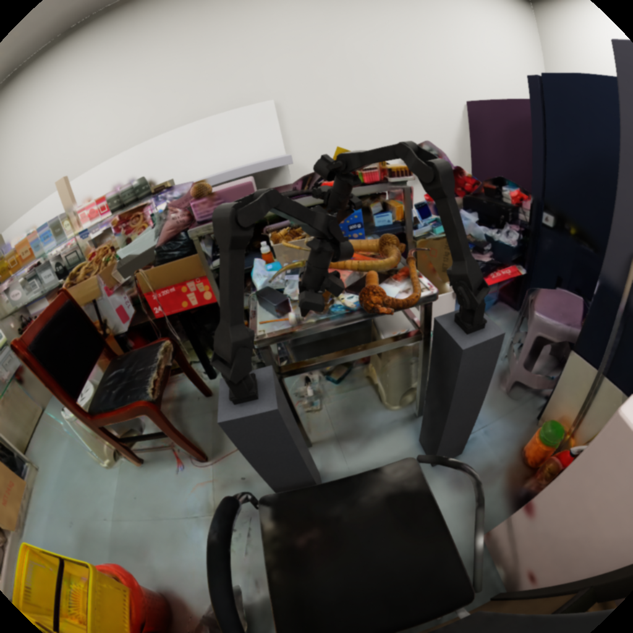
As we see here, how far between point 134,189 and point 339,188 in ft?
4.50

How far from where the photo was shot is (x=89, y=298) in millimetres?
1200

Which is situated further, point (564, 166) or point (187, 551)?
point (564, 166)

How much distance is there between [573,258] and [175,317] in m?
2.47

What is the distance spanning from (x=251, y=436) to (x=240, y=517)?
0.64 meters

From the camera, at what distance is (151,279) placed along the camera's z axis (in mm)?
1295

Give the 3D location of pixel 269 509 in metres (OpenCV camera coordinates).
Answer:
(-0.114, 0.470, 0.587)

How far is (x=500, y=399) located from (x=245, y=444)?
3.841ft

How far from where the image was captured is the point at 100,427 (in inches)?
39.06

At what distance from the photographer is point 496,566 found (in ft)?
1.87

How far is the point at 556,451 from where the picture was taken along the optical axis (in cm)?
79.5

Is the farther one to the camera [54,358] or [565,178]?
[565,178]

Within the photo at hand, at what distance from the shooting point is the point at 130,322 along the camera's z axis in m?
1.46

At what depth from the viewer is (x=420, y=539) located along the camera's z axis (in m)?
0.46

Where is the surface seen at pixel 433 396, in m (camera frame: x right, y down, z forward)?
(0.376, 0.257, 0.850)

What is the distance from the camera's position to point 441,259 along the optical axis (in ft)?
4.57

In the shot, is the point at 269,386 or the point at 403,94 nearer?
the point at 269,386

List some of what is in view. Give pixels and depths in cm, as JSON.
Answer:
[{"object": "red wooden chair", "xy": [78, 344], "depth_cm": 103.0}, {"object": "black office chair", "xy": [345, 543], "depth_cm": 49.2}, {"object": "large yellow brown pipe", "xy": [393, 248], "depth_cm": 92.6}, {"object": "orange bottle", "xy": [538, 449], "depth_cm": 77.9}, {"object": "orange brown pipe", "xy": [387, 304], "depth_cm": 75.2}]
